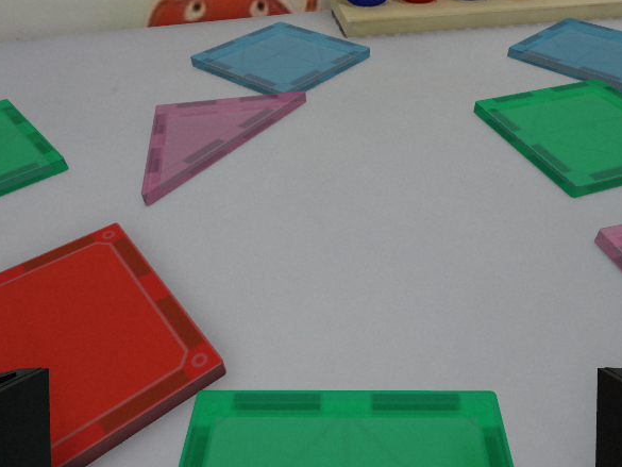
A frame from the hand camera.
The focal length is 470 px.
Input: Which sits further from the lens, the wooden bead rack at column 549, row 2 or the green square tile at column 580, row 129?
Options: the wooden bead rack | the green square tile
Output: the wooden bead rack
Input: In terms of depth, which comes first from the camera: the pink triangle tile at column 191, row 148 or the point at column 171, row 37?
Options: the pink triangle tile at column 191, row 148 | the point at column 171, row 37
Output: the pink triangle tile at column 191, row 148
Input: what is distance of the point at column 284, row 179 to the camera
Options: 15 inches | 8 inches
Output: 8 inches
